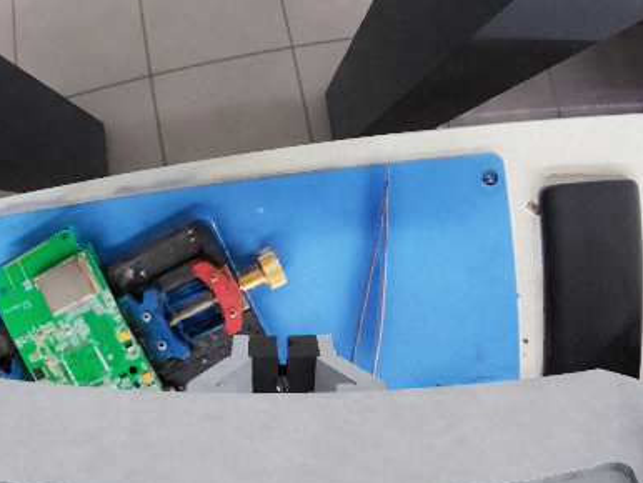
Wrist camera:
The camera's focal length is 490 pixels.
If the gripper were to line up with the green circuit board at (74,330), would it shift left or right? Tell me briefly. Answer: My answer: left.
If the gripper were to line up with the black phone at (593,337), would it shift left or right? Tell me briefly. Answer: My answer: right.
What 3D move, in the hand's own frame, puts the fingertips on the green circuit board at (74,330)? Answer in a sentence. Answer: Shift 0.090 m to the left, 0.013 m down and 0.035 m forward.
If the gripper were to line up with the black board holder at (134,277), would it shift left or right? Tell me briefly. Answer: My answer: left.
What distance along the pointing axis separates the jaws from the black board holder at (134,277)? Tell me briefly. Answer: The black board holder at (134,277) is 0.049 m ahead.
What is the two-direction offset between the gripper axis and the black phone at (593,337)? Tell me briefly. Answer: Move 0.172 m to the right and 0.030 m down.
